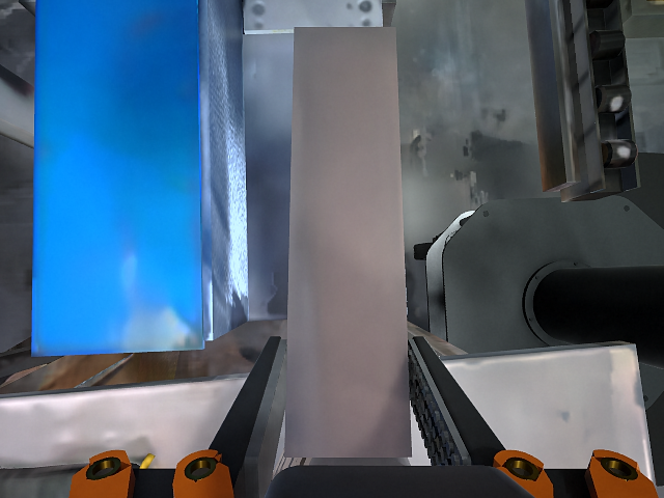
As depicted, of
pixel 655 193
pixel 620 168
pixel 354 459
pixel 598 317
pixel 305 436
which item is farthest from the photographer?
pixel 655 193

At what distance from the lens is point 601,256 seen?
82.6 cm

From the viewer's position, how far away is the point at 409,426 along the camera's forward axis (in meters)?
0.136

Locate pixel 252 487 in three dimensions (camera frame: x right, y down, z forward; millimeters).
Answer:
(-18, 54, 86)

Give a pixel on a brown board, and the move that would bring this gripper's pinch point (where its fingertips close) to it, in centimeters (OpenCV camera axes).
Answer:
(343, 188), offset (-0.1, -6.8, 0.4)

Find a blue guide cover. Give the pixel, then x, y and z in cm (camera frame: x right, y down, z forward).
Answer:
[114, 213], at (-12.7, -2.1, 22.3)

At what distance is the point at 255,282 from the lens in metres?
0.316

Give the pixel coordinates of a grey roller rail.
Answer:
[564,37]

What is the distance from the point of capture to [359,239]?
0.491 ft

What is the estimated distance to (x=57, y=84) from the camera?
0.750 ft

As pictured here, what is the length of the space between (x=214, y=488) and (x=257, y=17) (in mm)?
364

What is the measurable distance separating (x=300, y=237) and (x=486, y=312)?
76.0cm

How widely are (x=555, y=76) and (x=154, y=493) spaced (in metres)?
0.439

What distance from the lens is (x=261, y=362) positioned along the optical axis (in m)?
0.126

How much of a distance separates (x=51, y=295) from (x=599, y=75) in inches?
18.59

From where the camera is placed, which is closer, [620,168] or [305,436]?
[305,436]

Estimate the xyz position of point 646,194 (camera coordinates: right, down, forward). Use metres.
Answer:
(0.937, -0.162, 1.134)

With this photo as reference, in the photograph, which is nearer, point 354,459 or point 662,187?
point 354,459

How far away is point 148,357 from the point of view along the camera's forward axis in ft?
3.187

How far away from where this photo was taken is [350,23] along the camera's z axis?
1.097 ft
